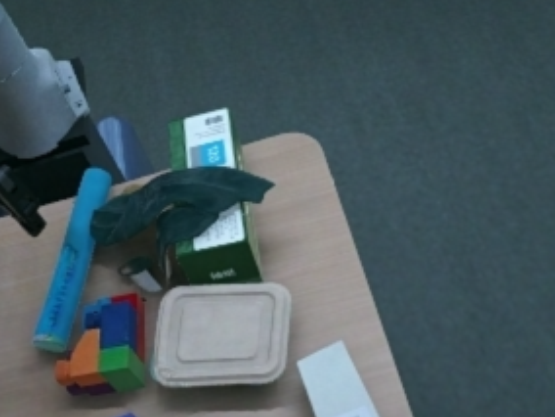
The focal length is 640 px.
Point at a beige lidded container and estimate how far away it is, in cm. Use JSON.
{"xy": [194, 316], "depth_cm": 79.0}
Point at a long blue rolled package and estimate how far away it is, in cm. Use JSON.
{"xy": [65, 296], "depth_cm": 86.8}
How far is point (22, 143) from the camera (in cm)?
104.7
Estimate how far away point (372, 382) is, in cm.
74.7
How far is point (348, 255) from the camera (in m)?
0.84
